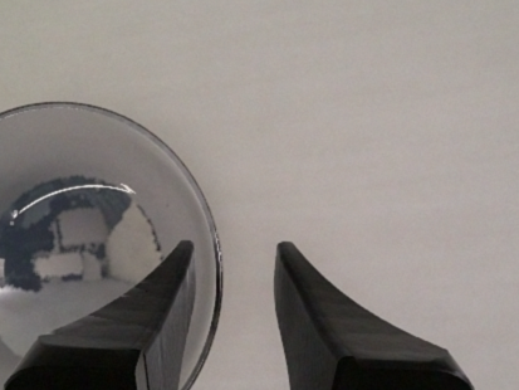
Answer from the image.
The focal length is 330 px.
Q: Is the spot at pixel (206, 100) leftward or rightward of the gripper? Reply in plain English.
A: Measured against the claw, the spot at pixel (206, 100) lies left.
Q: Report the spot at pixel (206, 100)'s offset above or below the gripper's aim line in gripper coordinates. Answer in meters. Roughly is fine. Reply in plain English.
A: The gripper's vertical error to the spot at pixel (206, 100), expressed in its own frame, is 0.05 metres up.
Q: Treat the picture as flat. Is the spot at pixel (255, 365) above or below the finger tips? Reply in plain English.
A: In the picture, the spot at pixel (255, 365) is below the finger tips.
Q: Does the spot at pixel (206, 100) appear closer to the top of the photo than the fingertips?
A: Yes.
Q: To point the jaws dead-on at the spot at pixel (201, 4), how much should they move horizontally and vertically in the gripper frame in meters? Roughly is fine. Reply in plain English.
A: Along its own axes, the gripper should go toward the spot at pixel (201, 4) by 0.02 metres left and 0.10 metres up.
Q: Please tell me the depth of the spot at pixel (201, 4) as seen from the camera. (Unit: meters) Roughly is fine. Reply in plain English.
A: Looking through the camera, the spot at pixel (201, 4) is about 0.21 metres away.
